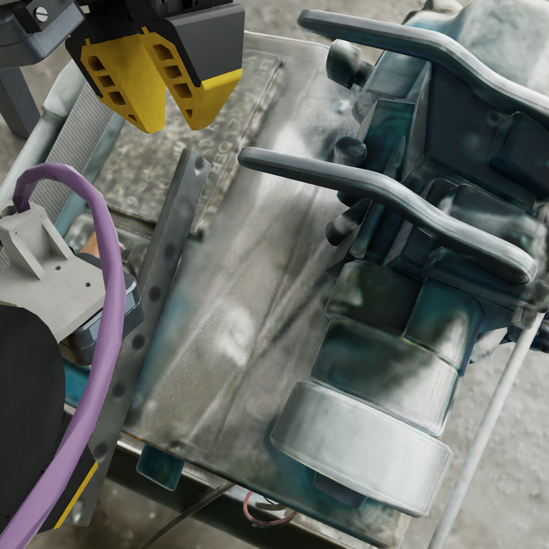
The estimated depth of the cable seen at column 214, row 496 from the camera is 107.2cm.
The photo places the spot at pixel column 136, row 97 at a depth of 41.2cm.
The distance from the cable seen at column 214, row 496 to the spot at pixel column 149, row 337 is 72.3cm.
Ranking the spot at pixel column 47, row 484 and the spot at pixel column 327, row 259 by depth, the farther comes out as the spot at pixel column 327, row 259.
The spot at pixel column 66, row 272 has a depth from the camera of 31.2cm.
